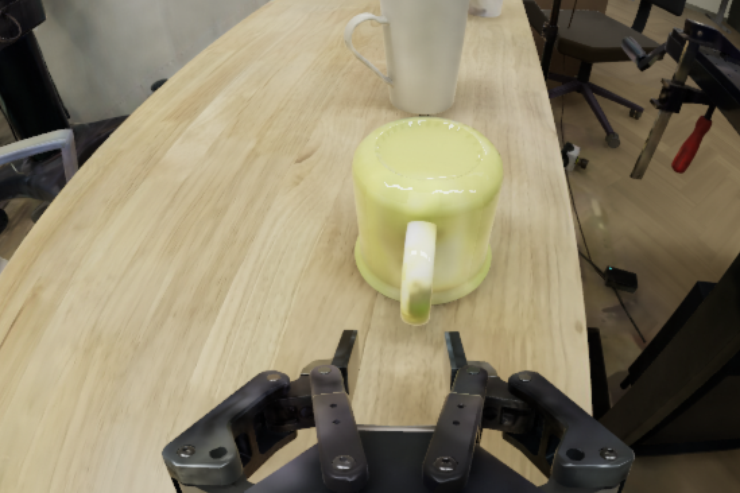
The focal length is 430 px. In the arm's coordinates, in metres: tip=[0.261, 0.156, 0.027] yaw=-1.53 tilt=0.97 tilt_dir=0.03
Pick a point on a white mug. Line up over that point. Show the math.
White mug: at (426, 59)
Where the gripper would land: (401, 385)
Error right in the picture ≈ 0.019 m
Error up in the picture ≈ 0.281 m
Picture right, in the arm's axes = (cos(yaw), sin(yaw)) = (cos(-1.53), sin(-1.53)) = (0.041, -0.999)
Picture up, in the arm's axes = (-sin(yaw), cos(yaw)) = (0.999, 0.041)
Move = error right × picture right + error up × picture up = 0.019 × (0.041, -0.999) + 0.281 × (0.999, 0.041) = (0.281, -0.007) m
New position = tip + move = (0.261, 0.156) + (0.281, -0.007) = (0.542, 0.149) m
Length of the move = √(0.281² + (-0.007)²) = 0.281 m
Already lined up (within 0.02 m)? 0.281 ≥ 0.02, so no
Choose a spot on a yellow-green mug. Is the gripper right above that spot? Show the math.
Yellow-green mug: at (410, 217)
Where the gripper would land: (401, 385)
Error right in the picture ≈ 0.004 m
Error up in the picture ≈ 0.059 m
Picture right, in the arm's axes = (cos(yaw), sin(yaw)) = (cos(-1.53), sin(-1.53)) = (0.041, -0.999)
Picture up, in the arm's axes = (-sin(yaw), cos(yaw)) = (0.999, 0.041)
Move = error right × picture right + error up × picture up = 0.004 × (0.041, -0.999) + 0.059 × (0.999, 0.041) = (0.059, -0.002) m
New position = tip + move = (0.261, 0.156) + (0.059, -0.002) = (0.320, 0.154) m
Length of the move = √(0.059² + (-0.002)²) = 0.059 m
Lined up (within 0.02 m)? 0.059 ≥ 0.02, so no
